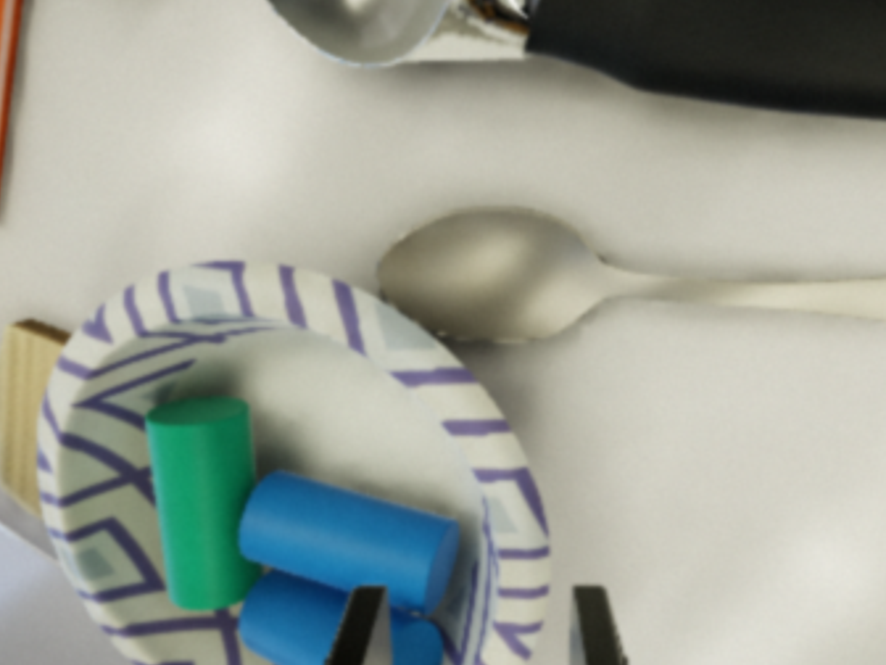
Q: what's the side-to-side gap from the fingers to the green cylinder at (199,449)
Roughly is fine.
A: left by 0.08m
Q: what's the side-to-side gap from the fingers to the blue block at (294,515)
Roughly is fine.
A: left by 0.06m
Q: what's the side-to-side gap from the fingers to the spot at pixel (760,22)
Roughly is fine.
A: right by 0.05m
